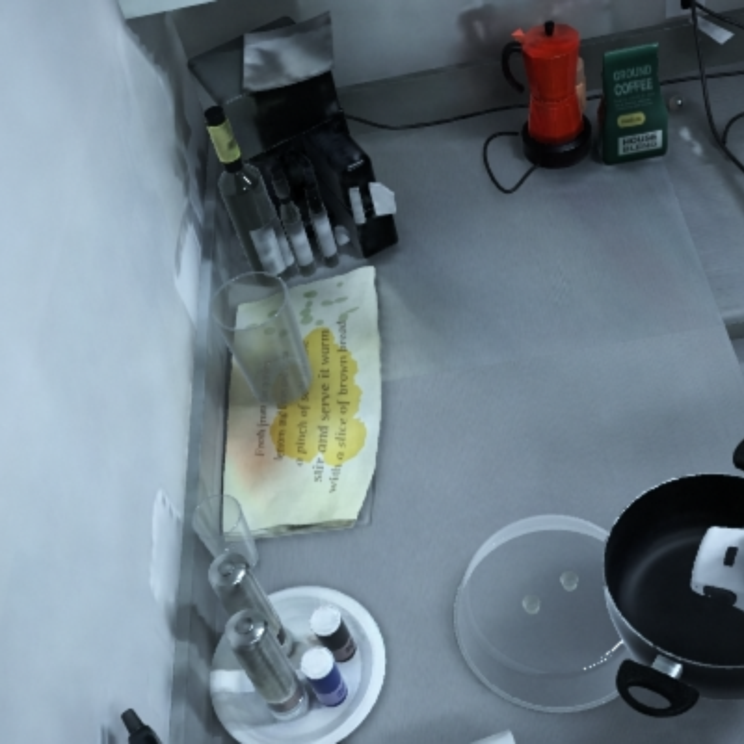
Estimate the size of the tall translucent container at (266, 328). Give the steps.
Real size: about 21.1 cm
Opposite edges: (236, 276), (297, 399)
Apparent size = sqrt((297 - 236)^2 + (399 - 276)^2) = 137 px
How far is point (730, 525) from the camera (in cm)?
129.6
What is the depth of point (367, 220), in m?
1.788
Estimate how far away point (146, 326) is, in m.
1.438
